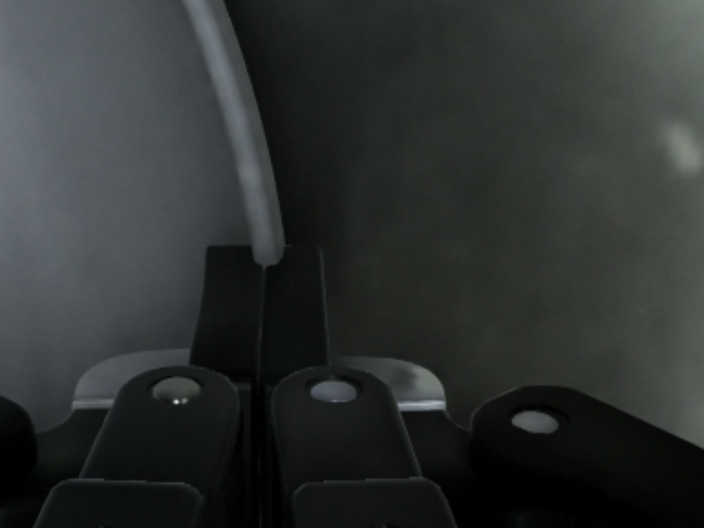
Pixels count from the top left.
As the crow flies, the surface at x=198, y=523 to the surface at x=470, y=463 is 3.0cm.
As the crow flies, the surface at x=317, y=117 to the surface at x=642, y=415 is 5.9cm.
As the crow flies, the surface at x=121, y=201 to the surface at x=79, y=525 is 8.2cm.
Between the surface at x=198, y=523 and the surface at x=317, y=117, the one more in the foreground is the surface at x=198, y=523.
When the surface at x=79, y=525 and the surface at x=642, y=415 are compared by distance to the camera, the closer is the surface at x=79, y=525.
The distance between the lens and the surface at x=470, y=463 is 12.4cm.
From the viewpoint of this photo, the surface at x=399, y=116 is 17.5cm away.
